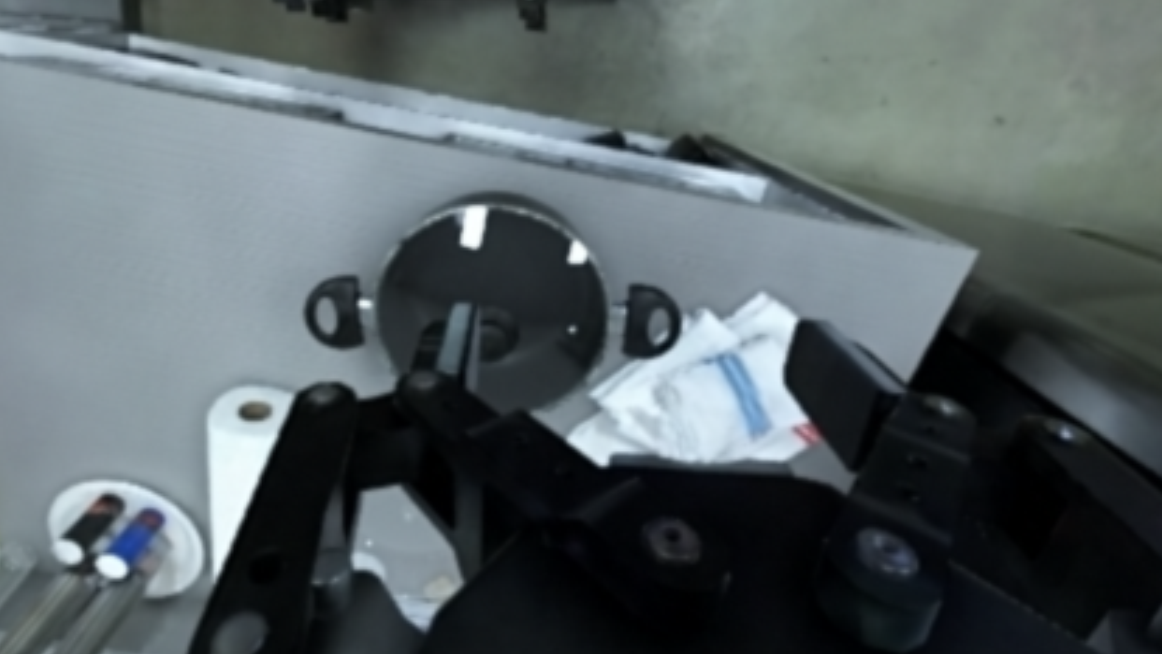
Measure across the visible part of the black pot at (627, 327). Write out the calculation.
Actual size ≈ 6.8 cm
Opposite edges: (612, 321), (681, 321)
Size in pixels = 681 − 612 = 69 px
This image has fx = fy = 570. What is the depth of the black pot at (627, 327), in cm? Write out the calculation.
Depth = focal length × actual size ÷ size in pixels = 570 × 6.8 ÷ 69 = 56.2 cm
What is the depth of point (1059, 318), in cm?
62.9
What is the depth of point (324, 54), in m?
1.454
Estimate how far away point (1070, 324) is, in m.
0.616
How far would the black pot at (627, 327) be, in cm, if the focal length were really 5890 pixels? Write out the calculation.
Depth = focal length × actual size ÷ size in pixels = 5890 × 6.8 ÷ 69 = 580.5 cm
